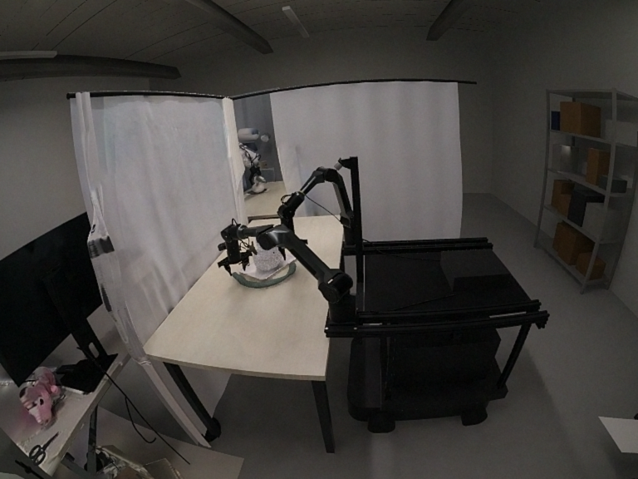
(1) Tell me if the green scarf at x=292, y=269 is beyond 200 centimetres from the camera. Write 1 for yes and 0 for no.
Solution: 0
(2) Report the depth value at the point at x=508, y=295. In cm, please. A rough figure will do. Just the number.
Solution: 95
(3) How far is the point at x=492, y=289 from the green scarf at x=292, y=269 (cm)? A rough figure will do. Just the number.
Solution: 90
(4) Going by depth from the camera, is the point at x=282, y=219 the nearer one relative to the point at x=452, y=329? Write 1 for yes and 0 for no.
Solution: 0
(5) Say the depth of the point at x=74, y=97. In cm, please. A rough figure will do. Just the number.
Solution: 58
(6) Depth estimate for the point at x=179, y=347, please. In cm, please. A rough figure will do. Just the number.
Solution: 90
(7) Find the depth of the point at x=209, y=368. In cm, please. A rough figure will do. Just the number.
Solution: 83
